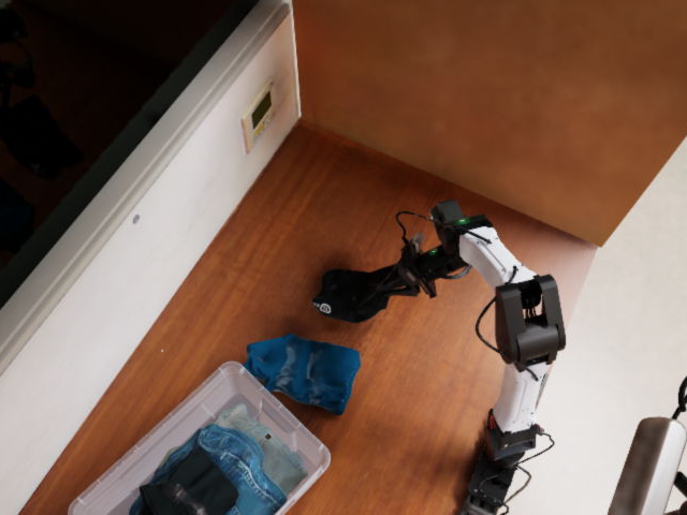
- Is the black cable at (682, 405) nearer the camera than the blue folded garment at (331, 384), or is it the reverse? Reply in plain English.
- The black cable sits closer.
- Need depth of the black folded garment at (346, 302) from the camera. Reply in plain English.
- Around 1.42 m.
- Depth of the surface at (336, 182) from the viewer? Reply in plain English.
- The camera is 1.66 m from the surface at (336, 182).
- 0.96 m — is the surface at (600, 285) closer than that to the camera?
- No
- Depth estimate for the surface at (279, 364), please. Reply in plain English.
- It's about 1.36 m away.
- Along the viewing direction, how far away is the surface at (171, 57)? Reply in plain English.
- 1.19 m, roughly.
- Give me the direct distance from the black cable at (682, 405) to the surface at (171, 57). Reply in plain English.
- About 1.00 m.
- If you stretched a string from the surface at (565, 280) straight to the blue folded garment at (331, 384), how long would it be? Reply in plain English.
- Around 0.60 m, point to point.
